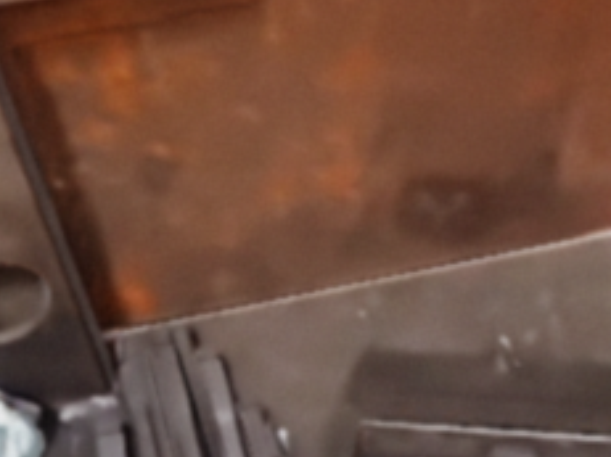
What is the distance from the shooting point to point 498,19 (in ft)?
2.473

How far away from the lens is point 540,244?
90.0cm

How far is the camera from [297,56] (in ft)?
2.454

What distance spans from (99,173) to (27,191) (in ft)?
0.185

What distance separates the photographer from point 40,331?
81.9 centimetres

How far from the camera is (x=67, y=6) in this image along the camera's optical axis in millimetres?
699

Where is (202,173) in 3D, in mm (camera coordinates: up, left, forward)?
(31, 57, 798)

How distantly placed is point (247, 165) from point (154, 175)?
0.052 meters

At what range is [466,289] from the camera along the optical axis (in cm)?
91.1

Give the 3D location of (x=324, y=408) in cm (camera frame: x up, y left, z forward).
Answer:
(-11.1, -1.1, 85.8)

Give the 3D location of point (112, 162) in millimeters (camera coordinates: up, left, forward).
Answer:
(35, 104, 779)

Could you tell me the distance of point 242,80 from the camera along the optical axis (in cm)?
75.3

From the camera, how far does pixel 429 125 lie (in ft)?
2.633

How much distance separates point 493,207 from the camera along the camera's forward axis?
86.5 centimetres
